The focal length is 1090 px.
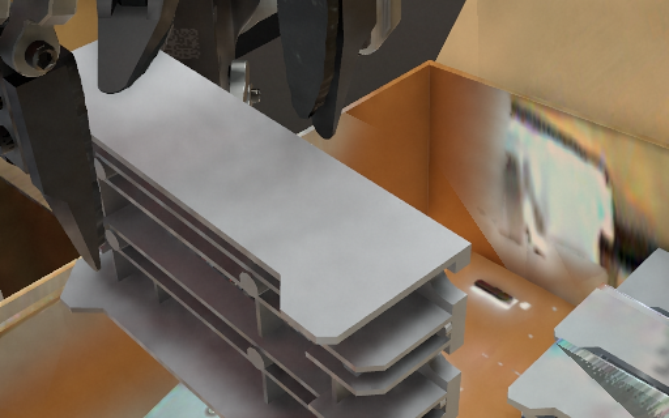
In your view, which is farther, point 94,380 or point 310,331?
point 94,380

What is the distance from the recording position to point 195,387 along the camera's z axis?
307 millimetres

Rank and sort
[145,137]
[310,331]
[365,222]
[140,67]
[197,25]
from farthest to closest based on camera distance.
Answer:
[197,25]
[140,67]
[145,137]
[365,222]
[310,331]

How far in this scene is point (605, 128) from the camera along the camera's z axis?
0.55 meters

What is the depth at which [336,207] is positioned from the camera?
0.25 meters

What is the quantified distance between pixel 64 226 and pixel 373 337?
7.4cm

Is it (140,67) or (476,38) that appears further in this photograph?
(476,38)

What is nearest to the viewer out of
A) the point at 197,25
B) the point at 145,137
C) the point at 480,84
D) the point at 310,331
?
the point at 310,331

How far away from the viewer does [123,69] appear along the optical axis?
297 mm

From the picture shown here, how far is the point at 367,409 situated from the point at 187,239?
65mm

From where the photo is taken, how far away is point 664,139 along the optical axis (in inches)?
21.18

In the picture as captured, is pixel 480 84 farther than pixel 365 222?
Yes

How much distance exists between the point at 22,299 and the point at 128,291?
0.16 m

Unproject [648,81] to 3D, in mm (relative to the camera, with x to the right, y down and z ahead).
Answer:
(155, -63, 538)

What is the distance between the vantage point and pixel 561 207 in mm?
599

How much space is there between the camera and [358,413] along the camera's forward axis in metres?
0.26

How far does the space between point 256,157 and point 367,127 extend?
0.33 m

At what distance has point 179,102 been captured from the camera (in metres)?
0.29

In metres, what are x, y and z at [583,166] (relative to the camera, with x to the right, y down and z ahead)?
(0.130, -0.022, 0.573)

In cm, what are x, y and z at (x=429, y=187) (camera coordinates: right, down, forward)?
(5.8, -1.3, 66.8)

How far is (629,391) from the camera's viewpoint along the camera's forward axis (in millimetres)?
485

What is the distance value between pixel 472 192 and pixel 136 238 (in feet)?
1.17

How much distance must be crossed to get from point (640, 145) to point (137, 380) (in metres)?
0.28
